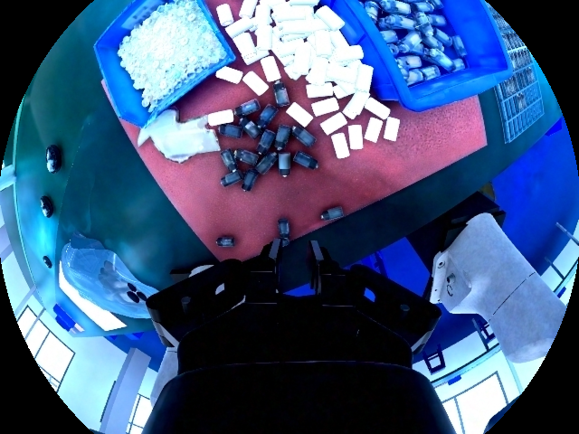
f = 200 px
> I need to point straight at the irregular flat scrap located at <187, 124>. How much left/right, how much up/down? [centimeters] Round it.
left: 12 centimeters, then up: 12 centimeters
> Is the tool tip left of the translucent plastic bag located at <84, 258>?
no
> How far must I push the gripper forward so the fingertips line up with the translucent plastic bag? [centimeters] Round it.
6 centimeters
